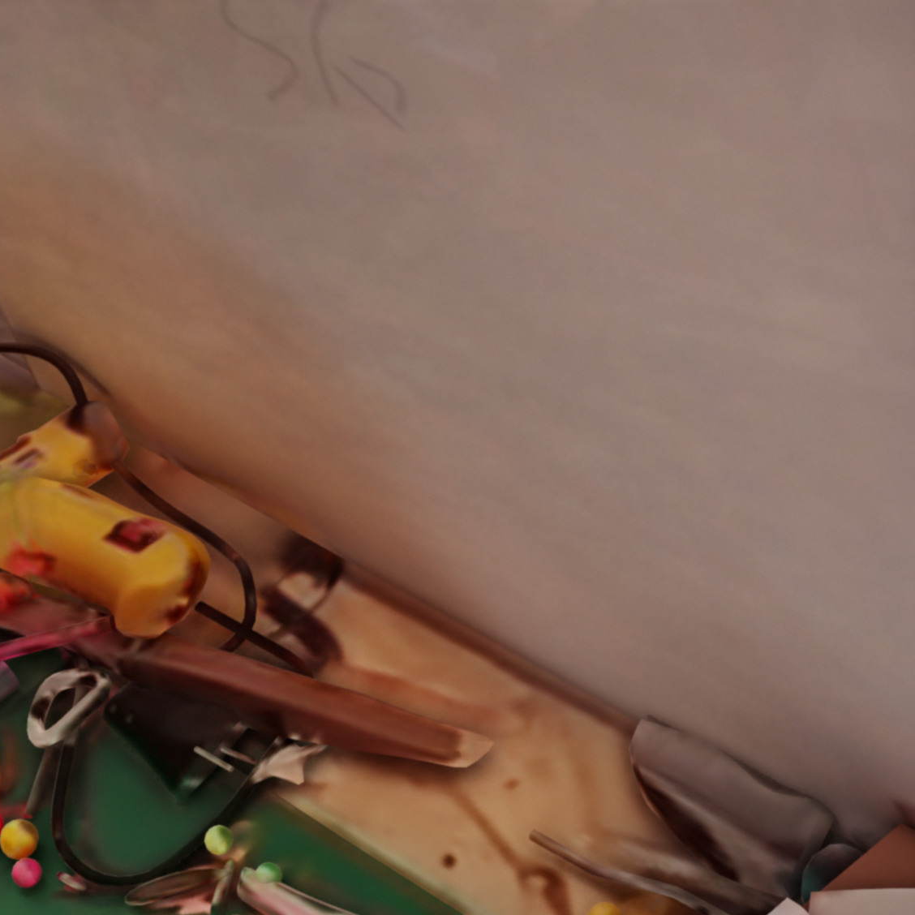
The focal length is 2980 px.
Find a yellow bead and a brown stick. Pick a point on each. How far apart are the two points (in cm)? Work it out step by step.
Yellow bead: at (19, 842), depth ~ 90.7 cm
Brown stick: at (315, 706), depth ~ 91.2 cm
Gap across the image ~ 9.9 cm
Depth gap = 91.2 - 90.7 = 0.5 cm
Straight-line distance = sqrt(gap across the image**2 + depth gap**2) = sqrt(9.9**2 + 0.5**2) = 9.9 cm
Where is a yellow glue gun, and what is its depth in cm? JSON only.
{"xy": [55, 526], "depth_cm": 96.2}
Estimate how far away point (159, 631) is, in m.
0.937
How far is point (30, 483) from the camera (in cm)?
98.4
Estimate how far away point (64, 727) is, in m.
0.931
